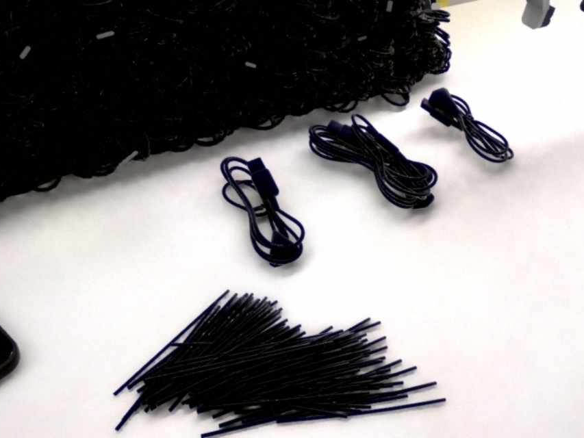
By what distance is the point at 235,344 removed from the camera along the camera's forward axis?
376mm

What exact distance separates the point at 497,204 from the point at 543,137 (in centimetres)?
12.9

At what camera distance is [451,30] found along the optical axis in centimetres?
75.2

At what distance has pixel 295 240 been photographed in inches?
17.93

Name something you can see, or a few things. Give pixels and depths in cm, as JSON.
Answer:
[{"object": "thin dark rod", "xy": [387, 408], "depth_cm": 35.5}]

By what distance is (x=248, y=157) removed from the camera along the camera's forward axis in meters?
0.526

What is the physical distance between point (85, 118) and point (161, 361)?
0.198 meters

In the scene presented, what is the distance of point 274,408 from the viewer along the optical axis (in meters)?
0.349

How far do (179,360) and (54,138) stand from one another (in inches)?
7.96

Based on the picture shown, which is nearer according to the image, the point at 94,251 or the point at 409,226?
the point at 94,251

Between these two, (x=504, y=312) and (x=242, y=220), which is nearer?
(x=504, y=312)

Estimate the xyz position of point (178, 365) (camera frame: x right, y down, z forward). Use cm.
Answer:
(-6.7, 8.6, 36.2)

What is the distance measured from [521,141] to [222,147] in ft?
0.928

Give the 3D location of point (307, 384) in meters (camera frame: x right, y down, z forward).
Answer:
(0.009, 0.098, 0.362)

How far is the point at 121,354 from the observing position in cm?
37.0

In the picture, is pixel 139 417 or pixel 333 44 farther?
pixel 333 44

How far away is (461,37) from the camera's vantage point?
0.739 metres

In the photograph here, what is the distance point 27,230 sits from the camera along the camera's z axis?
1.442 feet
